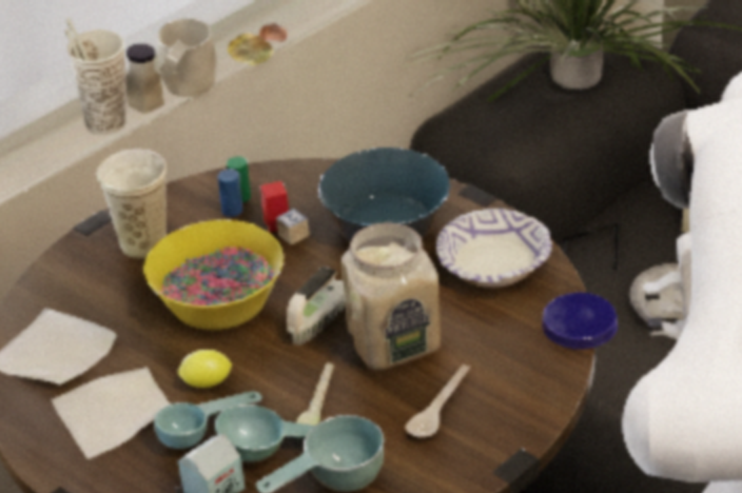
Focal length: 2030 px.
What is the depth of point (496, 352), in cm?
252.2
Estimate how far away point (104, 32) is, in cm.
316.7
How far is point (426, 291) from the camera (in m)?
2.45
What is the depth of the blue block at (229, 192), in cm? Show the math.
True span ~ 6.6 cm
Opposite edges: (227, 168), (232, 216)
Span in the image = sqrt((232 - 227)**2 + (216 - 168)**2) = 48 px
Distance from the camera = focal length * true span / span in the image = 2030 * 6.6 / 48 = 279.1 cm
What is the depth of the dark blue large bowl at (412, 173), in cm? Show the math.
True span ~ 17.1 cm
Opposite edges: (320, 196), (448, 192)
Span in the image = sqrt((448 - 320)**2 + (196 - 192)**2) = 128 px
Distance from the camera = focal length * true span / span in the image = 2030 * 17.1 / 128 = 271.2 cm
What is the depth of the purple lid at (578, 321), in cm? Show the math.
True span ~ 9.4 cm
Opposite edges: (542, 321), (617, 321)
Span in the image = 617 - 542 = 75 px
Distance from the camera = focal length * true span / span in the image = 2030 * 9.4 / 75 = 254.4 cm
